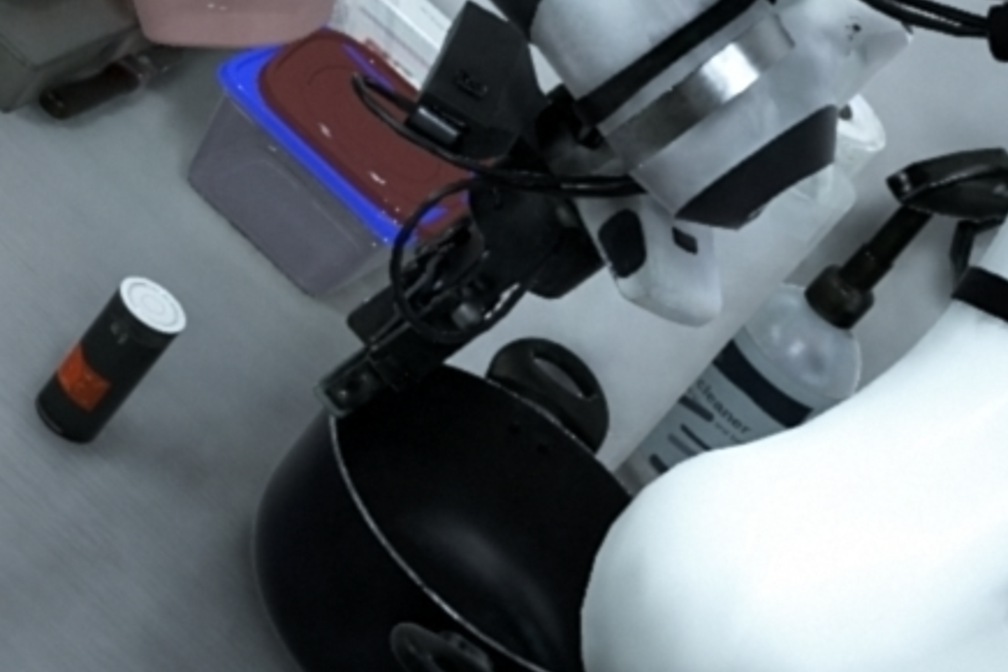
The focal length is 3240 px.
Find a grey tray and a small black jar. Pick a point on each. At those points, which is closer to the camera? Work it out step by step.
Grey tray: pixel (54, 35), depth ≈ 201.4 cm
Small black jar: pixel (98, 395), depth ≈ 173.9 cm
Comparison: 173.9 < 201.4
Closer: small black jar
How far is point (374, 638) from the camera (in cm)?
166.9
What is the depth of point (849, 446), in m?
0.999
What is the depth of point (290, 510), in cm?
171.9
